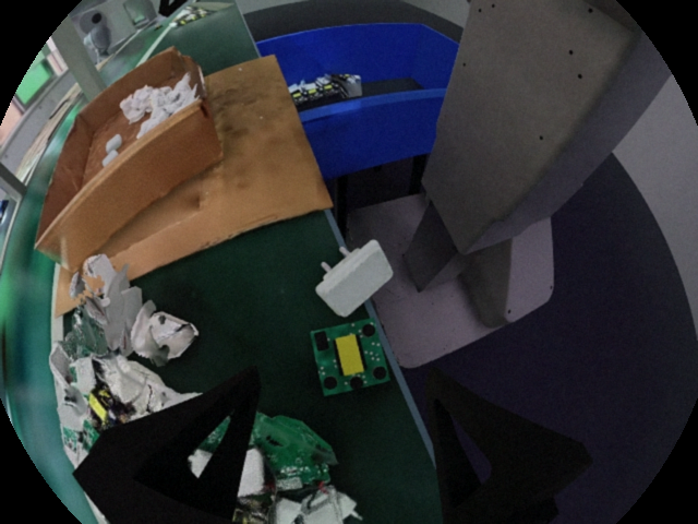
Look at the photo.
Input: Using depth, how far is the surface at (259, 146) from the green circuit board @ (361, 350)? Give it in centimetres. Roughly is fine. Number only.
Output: 22
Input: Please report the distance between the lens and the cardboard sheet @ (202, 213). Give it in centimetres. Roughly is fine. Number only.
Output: 21
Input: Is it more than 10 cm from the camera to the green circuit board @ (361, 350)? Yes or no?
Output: yes
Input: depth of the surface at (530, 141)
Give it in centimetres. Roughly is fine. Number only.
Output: 19
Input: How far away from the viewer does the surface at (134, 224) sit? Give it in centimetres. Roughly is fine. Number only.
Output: 21
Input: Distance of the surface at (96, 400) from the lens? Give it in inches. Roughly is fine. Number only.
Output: 4
